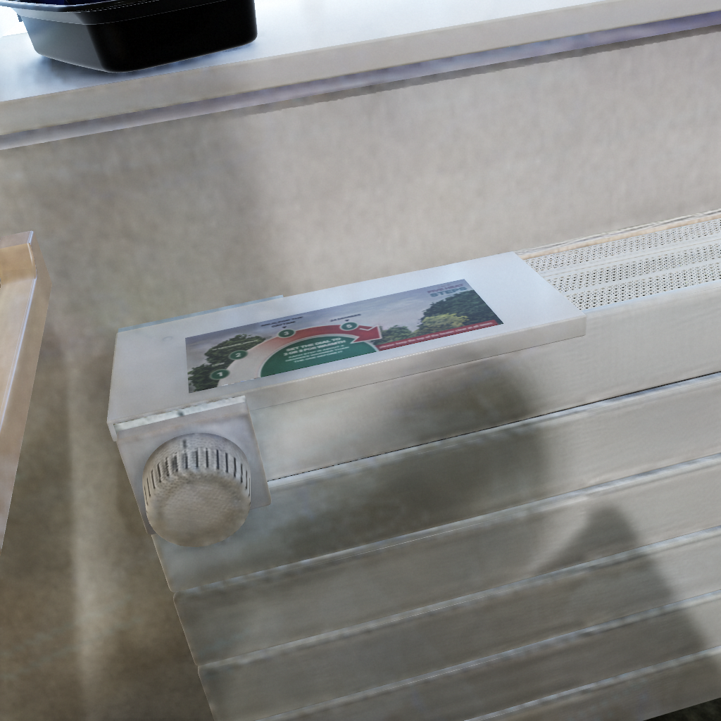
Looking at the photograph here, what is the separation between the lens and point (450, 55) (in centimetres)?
51.6

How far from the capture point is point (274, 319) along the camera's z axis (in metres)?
0.551

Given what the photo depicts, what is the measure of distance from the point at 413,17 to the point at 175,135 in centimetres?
18.9

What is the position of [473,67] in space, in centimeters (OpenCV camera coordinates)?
(7.8, -20.1, 53.9)

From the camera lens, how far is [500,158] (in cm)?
57.5

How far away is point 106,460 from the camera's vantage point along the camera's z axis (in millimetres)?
622

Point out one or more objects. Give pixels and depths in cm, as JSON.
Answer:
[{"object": "knob", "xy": [193, 478], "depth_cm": 43.9}, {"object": "printed leaflet", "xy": [415, 325], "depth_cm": 51.7}]

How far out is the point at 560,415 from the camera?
541mm

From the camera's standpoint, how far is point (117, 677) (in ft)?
2.409

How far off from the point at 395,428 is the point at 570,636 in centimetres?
27.9

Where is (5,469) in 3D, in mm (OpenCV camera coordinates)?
(-131, 40, 290)

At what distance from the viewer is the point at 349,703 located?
0.627 meters

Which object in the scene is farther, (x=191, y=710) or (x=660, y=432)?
(x=191, y=710)

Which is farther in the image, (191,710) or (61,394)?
(191,710)

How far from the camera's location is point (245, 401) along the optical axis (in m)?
0.475

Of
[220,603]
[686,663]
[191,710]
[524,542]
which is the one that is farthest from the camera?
[191,710]

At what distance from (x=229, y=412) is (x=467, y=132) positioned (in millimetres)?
265

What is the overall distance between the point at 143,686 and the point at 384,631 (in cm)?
29.0
